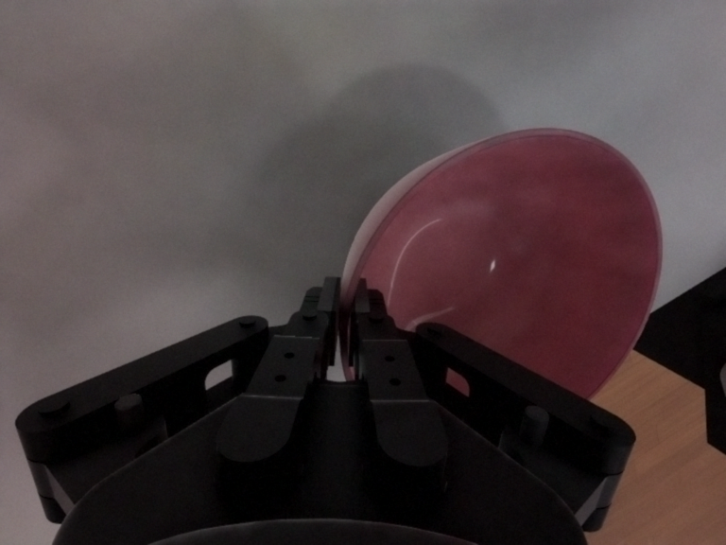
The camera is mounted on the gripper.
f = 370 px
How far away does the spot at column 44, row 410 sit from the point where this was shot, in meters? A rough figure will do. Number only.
0.07
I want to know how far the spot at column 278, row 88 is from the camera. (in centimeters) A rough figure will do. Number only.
19
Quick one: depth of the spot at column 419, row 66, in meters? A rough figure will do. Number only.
0.21
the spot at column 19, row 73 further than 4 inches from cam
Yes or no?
Yes.
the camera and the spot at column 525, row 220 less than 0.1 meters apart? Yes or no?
No.
